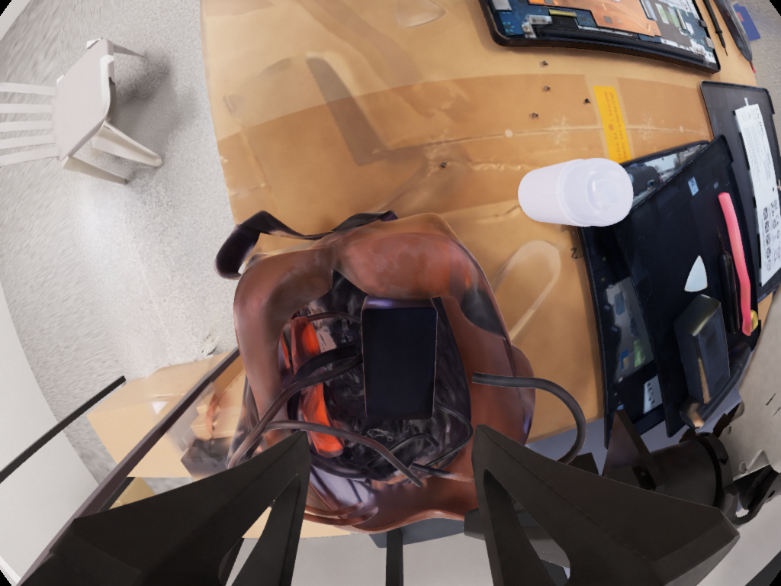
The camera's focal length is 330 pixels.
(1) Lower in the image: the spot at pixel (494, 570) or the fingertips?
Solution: the spot at pixel (494, 570)
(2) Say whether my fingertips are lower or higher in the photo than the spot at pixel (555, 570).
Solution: higher
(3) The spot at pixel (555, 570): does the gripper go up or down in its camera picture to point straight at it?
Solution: down
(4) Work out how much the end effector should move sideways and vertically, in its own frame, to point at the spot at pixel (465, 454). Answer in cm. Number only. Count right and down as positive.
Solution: 7, 13
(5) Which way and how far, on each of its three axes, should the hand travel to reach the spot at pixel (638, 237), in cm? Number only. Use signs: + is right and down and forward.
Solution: 20, -6, 14
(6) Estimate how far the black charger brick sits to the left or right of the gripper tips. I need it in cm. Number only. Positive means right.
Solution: 1
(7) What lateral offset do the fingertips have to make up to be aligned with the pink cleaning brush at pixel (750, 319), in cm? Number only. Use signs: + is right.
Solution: 42
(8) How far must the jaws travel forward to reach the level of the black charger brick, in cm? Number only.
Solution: 6
